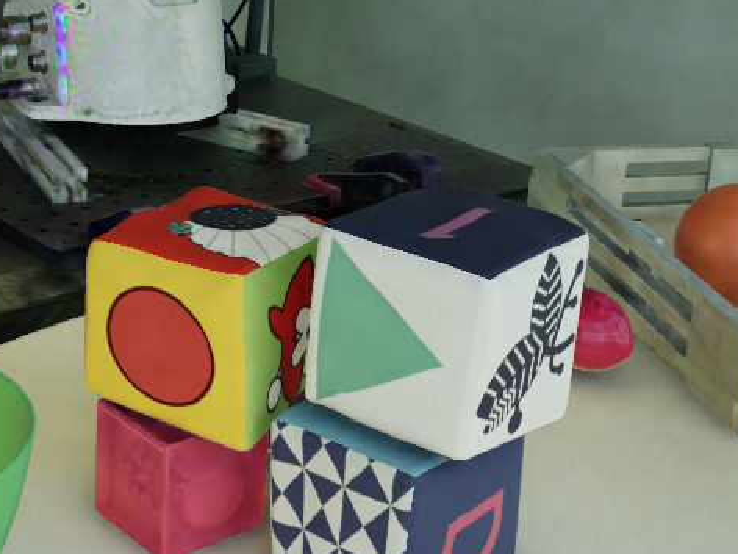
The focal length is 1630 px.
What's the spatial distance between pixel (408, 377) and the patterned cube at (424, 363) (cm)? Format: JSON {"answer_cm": 0.9}
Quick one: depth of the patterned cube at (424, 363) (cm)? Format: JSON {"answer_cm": 59.8}
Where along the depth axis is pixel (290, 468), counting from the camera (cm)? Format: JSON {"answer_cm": 64.7}
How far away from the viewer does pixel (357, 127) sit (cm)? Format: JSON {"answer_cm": 141.8}
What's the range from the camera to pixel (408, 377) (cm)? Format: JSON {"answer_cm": 60.4}
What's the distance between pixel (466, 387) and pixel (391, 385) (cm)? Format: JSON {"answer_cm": 3.2}
